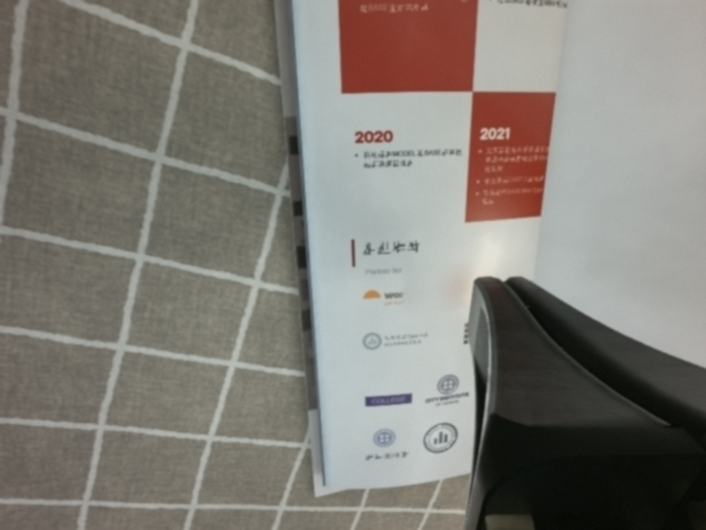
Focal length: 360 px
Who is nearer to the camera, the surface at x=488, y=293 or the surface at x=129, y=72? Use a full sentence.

The nearer to the camera, of the surface at x=488, y=293 and the surface at x=129, y=72, is the surface at x=488, y=293.

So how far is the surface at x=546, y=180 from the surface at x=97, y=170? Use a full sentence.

The surface at x=546, y=180 and the surface at x=97, y=170 sit about 170 mm from each other.

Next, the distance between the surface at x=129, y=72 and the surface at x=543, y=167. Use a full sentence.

The surface at x=129, y=72 and the surface at x=543, y=167 sit about 156 mm from each other.

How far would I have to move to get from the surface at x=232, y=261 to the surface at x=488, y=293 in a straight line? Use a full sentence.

distance from the surface at x=232, y=261 to the surface at x=488, y=293 is roughly 99 mm

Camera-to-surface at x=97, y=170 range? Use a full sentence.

From where the picture was taken, the surface at x=97, y=170 is about 126 mm away.

